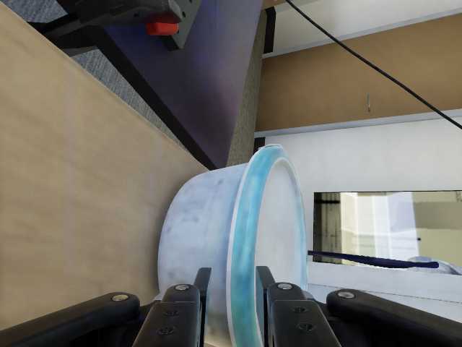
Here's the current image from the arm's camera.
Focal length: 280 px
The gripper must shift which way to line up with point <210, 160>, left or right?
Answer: Left.
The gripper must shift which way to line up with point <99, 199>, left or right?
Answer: Left.
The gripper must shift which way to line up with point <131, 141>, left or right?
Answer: Left.
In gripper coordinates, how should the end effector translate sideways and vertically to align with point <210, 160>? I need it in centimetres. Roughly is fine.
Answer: You'd move 2 centimetres left and 9 centimetres up.
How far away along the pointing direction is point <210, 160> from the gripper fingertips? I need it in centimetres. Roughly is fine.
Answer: About 19 centimetres, forward only.
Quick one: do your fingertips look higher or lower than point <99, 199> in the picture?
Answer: The fingertips are lower in the picture.
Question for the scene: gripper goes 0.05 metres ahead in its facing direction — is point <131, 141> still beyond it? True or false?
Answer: False.
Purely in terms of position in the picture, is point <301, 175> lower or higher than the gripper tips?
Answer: In the picture, point <301, 175> appears higher than the gripper tips.
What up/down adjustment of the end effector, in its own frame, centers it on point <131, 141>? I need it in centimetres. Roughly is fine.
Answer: Go 8 centimetres up.
